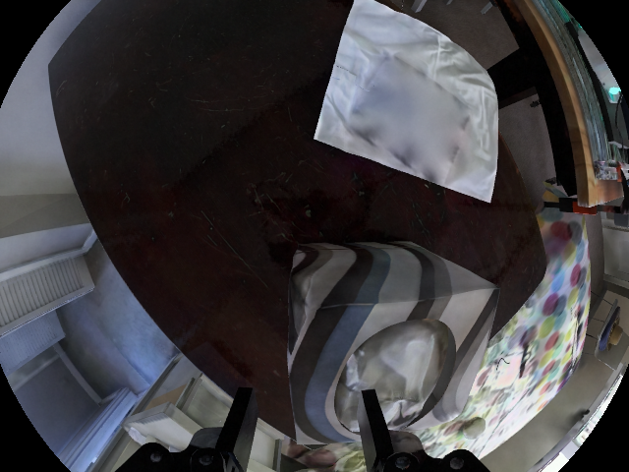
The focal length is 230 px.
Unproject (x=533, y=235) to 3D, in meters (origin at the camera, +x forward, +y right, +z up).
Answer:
(0.228, 0.309, 0.001)

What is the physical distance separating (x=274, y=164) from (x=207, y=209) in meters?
0.078

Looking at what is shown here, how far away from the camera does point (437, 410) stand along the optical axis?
0.344 ft

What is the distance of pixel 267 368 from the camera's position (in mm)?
239

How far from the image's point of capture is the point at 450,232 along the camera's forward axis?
222 mm

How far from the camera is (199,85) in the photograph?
19.1 cm

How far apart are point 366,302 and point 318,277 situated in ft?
0.104

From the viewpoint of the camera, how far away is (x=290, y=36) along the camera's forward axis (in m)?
0.186

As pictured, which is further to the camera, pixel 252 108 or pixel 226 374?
pixel 226 374

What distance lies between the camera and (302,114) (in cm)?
20.1

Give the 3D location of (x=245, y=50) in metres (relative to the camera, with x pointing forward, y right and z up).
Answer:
(0.187, -0.074, 0.197)

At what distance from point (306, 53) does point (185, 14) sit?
0.188m

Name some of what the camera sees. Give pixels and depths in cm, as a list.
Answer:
- white paper sheet [403, 91]: 19.8 cm
- striped tissue box [379, 290]: 10.5 cm

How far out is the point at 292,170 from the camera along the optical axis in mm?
208

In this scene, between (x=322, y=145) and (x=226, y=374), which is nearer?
(x=322, y=145)

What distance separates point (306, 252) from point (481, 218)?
0.204 m

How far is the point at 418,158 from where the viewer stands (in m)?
0.209
